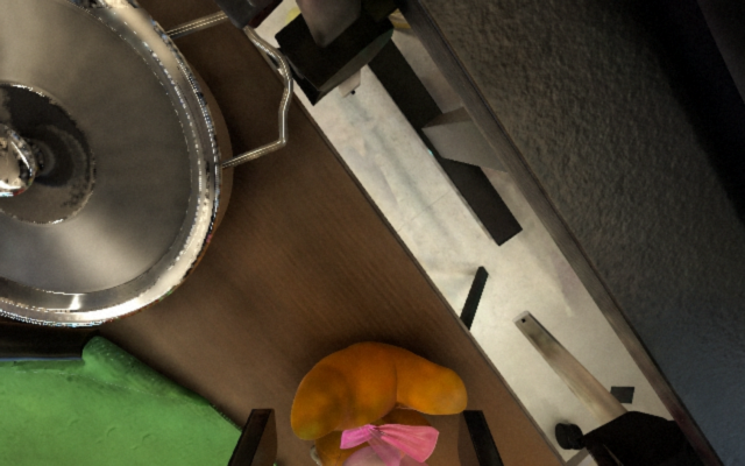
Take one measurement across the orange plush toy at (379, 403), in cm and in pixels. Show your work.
True size ≈ 5.5 cm
Endpoints: (293, 403), (466, 403)
Size in the image = 466 − 293 = 173 px
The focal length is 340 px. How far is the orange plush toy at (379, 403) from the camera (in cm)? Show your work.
Distance = focal length × true size ÷ size in the image = 340 × 5.5 ÷ 173 = 10.8 cm
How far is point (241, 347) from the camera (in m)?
0.140
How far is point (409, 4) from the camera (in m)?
0.081
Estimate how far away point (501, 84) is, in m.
0.079
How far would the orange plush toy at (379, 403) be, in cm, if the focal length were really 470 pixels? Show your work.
Distance = focal length × true size ÷ size in the image = 470 × 5.5 ÷ 173 = 14.9 cm
